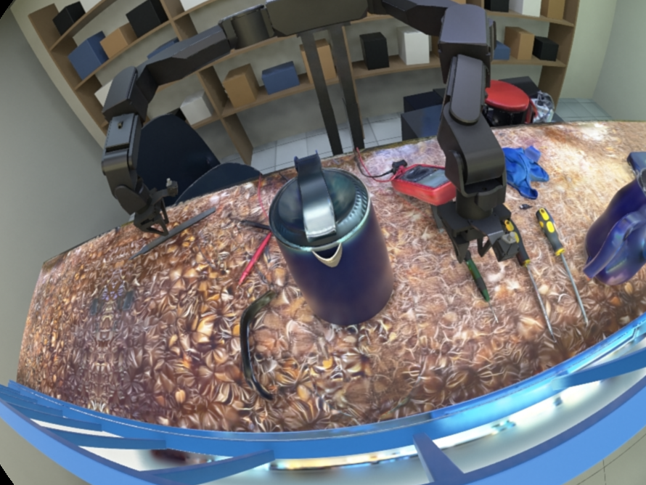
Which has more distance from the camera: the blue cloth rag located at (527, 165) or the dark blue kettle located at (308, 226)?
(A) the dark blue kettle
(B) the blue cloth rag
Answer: B
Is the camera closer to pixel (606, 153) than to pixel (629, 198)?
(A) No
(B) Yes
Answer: A
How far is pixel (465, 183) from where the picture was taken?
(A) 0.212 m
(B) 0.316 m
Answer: B
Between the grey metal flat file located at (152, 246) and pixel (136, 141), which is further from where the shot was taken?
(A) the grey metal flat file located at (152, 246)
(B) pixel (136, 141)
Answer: A
